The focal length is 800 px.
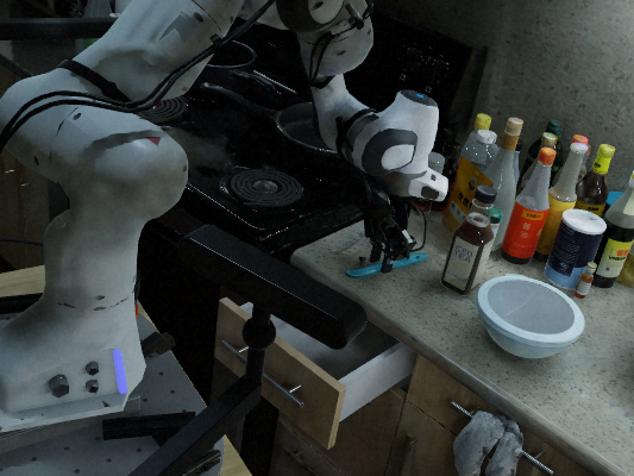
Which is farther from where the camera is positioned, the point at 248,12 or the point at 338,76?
the point at 338,76

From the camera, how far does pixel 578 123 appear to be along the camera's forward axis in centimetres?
170.3

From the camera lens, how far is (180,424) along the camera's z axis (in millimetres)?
1053

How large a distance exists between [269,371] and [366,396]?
0.600 ft

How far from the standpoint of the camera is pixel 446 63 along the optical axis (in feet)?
5.787

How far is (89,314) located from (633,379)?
93.8 centimetres

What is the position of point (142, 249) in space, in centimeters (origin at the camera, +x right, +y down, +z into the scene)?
(-39.1, 2.5, 179.1)

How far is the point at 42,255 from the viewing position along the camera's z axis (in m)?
2.476

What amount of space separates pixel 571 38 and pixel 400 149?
581mm

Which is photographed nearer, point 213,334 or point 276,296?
point 276,296

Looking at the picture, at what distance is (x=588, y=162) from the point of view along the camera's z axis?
5.631ft

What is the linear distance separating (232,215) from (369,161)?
347mm

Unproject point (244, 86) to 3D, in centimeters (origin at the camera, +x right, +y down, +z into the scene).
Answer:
(-18.3, -38.4, 202.1)

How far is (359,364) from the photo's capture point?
1.532 m

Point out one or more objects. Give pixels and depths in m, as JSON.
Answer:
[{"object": "black pan", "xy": [289, 148], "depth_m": 1.721}, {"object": "soy sauce bottle", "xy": [608, 257], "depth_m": 1.573}]

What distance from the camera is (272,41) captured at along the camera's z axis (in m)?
2.142

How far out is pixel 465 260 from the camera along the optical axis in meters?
1.481

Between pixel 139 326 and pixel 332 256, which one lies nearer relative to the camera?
pixel 139 326
